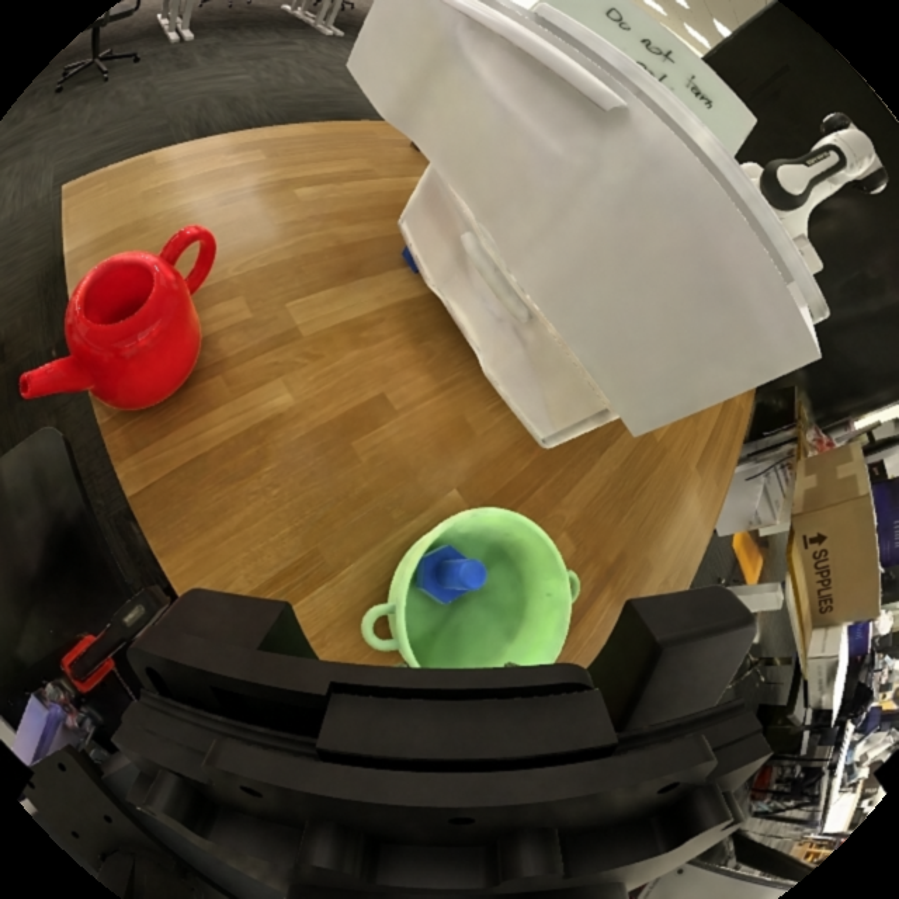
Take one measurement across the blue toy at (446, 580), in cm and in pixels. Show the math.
Physical size ≈ 4.5 cm
Edge pixels: (435, 601), (461, 553)
Size in the image = √((461 - 435)² + (601 - 553)²) = 55 px
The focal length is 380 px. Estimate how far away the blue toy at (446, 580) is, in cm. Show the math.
Depth = focal length × physical size / size in the image = 380 × 4.5 / 55 = 31.1 cm
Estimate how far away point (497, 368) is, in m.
0.314
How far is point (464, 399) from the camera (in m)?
0.377
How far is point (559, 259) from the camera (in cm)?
10.9
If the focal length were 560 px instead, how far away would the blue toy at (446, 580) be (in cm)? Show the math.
Depth = focal length × physical size / size in the image = 560 × 4.5 / 55 = 45.8 cm
